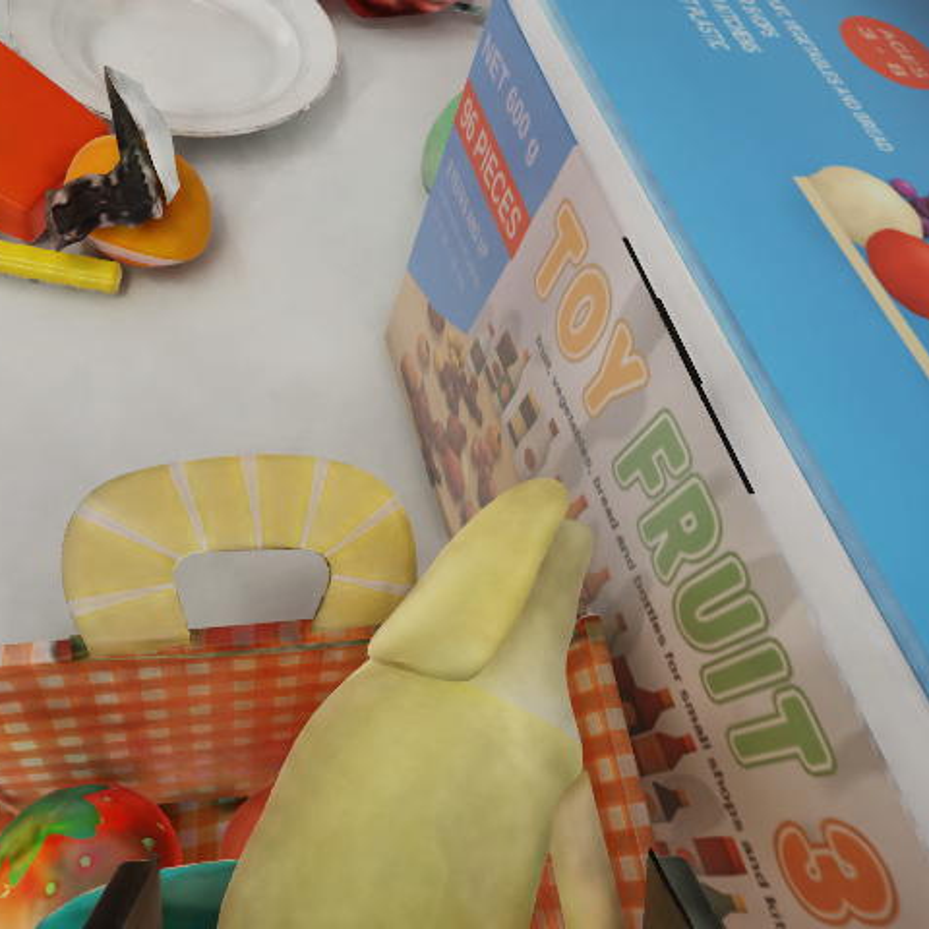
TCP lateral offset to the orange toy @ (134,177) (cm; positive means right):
-10.3
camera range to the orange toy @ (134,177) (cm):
30.6
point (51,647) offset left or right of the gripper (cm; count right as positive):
-7.7
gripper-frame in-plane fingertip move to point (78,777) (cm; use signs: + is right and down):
[-9.0, 1.9]
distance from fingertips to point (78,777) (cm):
11.4
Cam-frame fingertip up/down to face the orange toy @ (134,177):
up
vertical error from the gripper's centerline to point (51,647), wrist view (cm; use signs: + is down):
-3.4
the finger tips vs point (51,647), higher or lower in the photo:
lower
